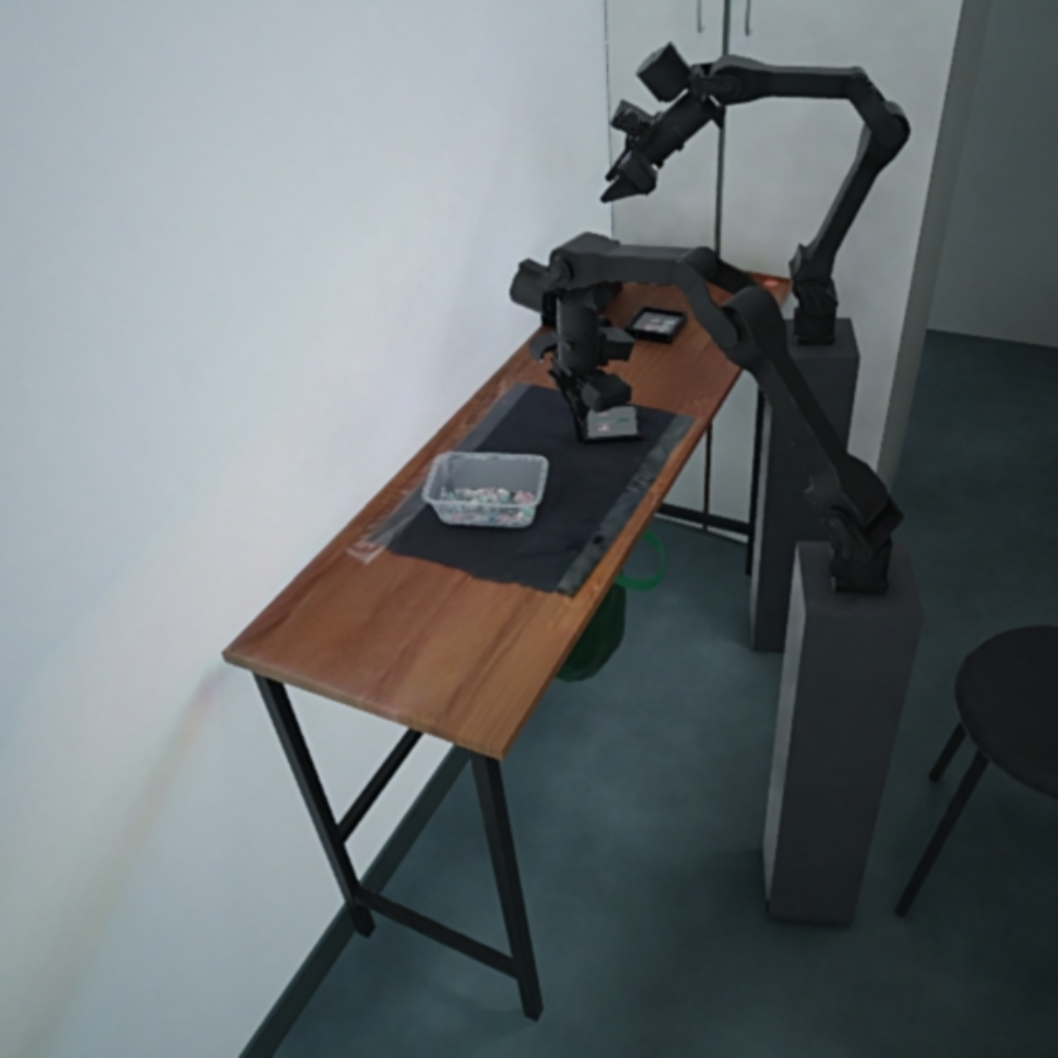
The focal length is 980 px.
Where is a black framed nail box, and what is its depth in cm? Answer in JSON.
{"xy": [638, 326], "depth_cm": 177.9}
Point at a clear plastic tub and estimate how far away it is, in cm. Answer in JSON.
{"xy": [465, 473], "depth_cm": 144.9}
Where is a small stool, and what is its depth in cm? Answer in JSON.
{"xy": [1012, 683], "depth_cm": 144.9}
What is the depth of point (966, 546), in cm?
234.3
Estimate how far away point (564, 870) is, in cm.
178.6
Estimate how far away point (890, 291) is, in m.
1.798
